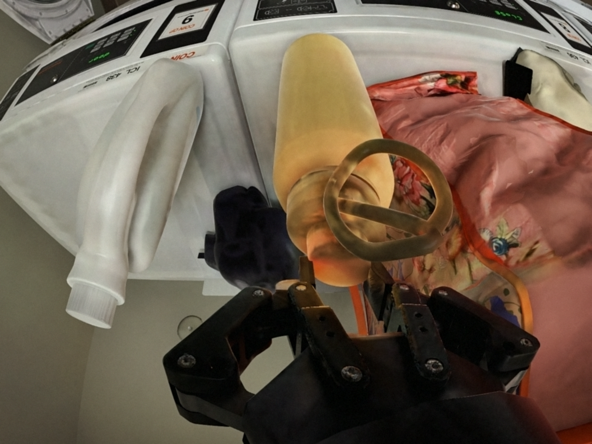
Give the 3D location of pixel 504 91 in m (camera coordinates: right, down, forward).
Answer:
(0.303, -0.189, 0.318)

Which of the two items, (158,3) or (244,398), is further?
(158,3)

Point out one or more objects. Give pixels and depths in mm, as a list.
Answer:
- white jug [155, 111]: 227 mm

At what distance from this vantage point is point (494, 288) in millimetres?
177

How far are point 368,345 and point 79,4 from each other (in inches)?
49.76

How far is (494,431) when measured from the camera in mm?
30

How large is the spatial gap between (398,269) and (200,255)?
1.556 ft

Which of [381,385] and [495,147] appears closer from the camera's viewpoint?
[381,385]

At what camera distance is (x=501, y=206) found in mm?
192

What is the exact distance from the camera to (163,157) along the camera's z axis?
26.3 centimetres

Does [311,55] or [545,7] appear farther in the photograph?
[545,7]

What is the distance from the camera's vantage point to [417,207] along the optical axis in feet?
0.99

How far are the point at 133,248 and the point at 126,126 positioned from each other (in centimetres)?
12.1

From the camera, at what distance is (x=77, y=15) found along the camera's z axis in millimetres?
632

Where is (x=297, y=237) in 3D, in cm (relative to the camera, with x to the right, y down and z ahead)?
(0.1, 0.9, 17.6)

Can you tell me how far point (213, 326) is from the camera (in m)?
0.10

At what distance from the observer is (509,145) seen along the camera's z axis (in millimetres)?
207

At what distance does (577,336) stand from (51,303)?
1.24m
